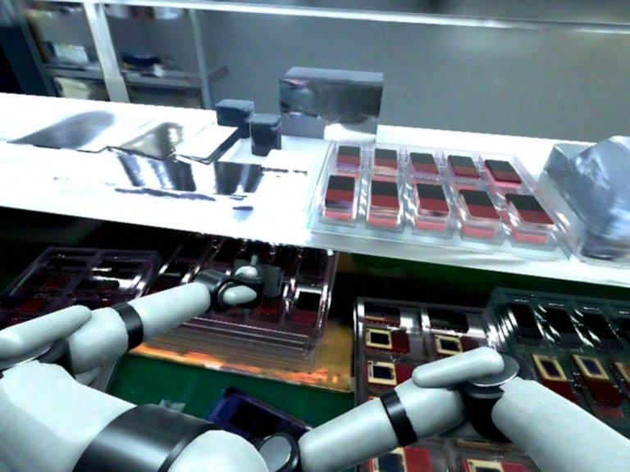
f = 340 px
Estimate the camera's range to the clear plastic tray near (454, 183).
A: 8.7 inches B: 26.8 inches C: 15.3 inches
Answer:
B
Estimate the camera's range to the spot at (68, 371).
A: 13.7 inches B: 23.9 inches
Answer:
A
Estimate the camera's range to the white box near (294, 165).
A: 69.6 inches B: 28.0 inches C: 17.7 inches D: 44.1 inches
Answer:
B
